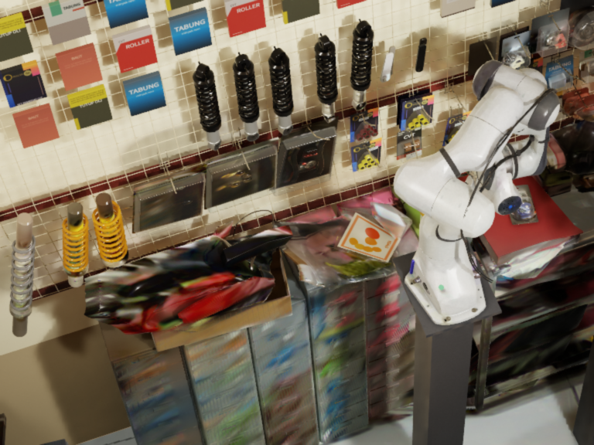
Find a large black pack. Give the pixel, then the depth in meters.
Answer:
(228, 168), 4.162 meters

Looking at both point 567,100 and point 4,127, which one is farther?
point 567,100

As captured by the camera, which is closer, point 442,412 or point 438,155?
point 438,155

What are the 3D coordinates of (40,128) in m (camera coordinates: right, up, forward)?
(-0.611, 0.224, 3.838)

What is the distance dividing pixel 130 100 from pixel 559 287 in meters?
1.757

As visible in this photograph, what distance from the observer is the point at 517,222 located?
4566 millimetres

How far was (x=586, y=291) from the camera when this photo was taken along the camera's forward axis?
5014mm

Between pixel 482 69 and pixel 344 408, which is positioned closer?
pixel 482 69

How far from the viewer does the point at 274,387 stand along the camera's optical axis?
481.8 centimetres

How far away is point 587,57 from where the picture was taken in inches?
173.63

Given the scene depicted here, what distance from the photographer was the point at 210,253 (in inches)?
170.79

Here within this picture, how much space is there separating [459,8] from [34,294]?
1.424 metres

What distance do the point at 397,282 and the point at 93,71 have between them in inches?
50.79

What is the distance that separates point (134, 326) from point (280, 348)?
20.40 inches

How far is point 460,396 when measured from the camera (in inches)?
174.95

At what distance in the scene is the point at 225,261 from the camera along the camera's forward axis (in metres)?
4.311

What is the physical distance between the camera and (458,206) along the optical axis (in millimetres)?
3678

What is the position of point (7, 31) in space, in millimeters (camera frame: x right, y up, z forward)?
(-635, 420, 3529)
